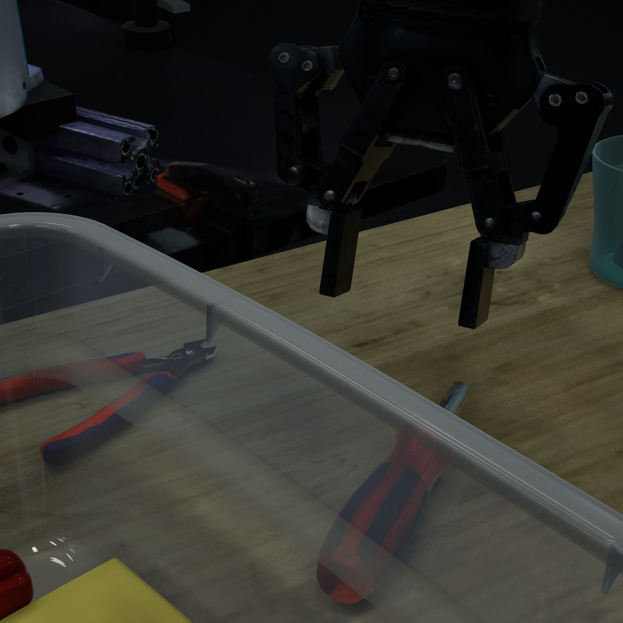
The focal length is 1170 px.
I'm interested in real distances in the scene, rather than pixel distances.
| point [576, 208] to point [174, 129] dist | 0.380 m. |
| distance from camera to point [256, 153] | 0.991 m. |
| point [174, 129]/point [52, 127] closer to camera | Point [52, 127]. |
| less depth (point [576, 208] vs point [568, 421]) | Point [568, 421]. |
| point [67, 25] depth from viewpoint | 1.333 m. |
